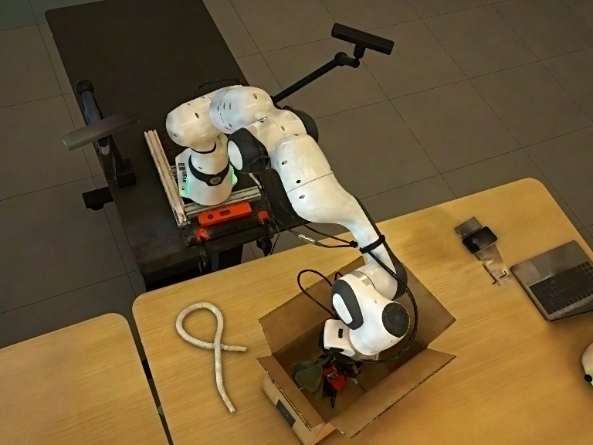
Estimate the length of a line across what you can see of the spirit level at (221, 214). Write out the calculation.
Actual size: about 16.7 cm
Edge pixels: (199, 220), (250, 208)
Size in pixels = sqrt((250 - 199)^2 + (220 - 208)^2) = 52 px
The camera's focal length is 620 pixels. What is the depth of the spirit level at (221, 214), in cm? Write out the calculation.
Depth = focal length * actual size / size in pixels = 620 * 16.7 / 52 = 199.1 cm
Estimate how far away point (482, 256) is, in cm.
204.6
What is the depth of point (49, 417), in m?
1.593
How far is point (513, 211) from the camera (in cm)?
216.7
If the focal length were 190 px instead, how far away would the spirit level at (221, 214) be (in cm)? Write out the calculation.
Depth = focal length * actual size / size in pixels = 190 * 16.7 / 52 = 61.0 cm
